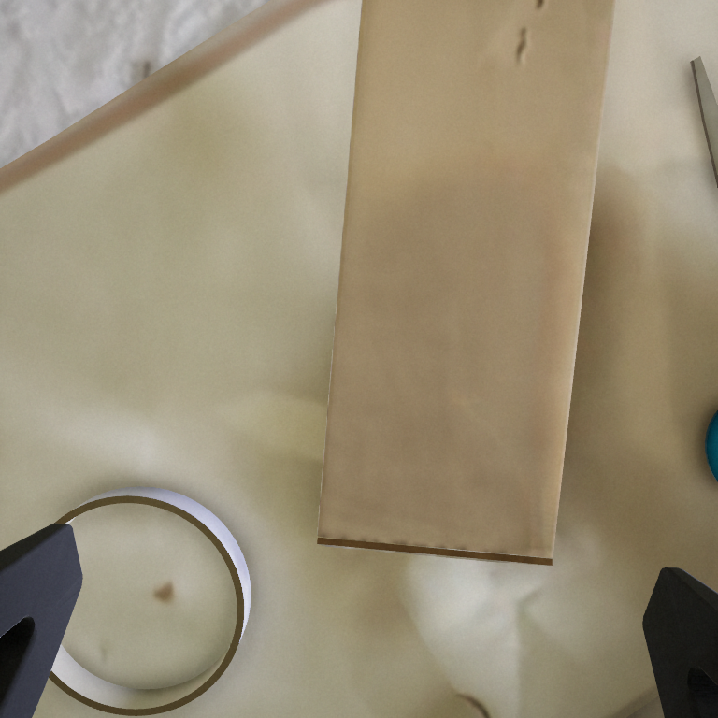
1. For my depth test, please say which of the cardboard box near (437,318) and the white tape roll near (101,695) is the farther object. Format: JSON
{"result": "white tape roll"}
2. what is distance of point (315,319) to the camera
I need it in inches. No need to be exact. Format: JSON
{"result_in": 9}
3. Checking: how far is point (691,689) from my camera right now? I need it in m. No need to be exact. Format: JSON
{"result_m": 0.09}
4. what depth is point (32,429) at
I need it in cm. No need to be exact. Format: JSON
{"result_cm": 22}
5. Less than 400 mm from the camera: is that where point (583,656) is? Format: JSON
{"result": true}
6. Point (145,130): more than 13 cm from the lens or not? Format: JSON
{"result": true}
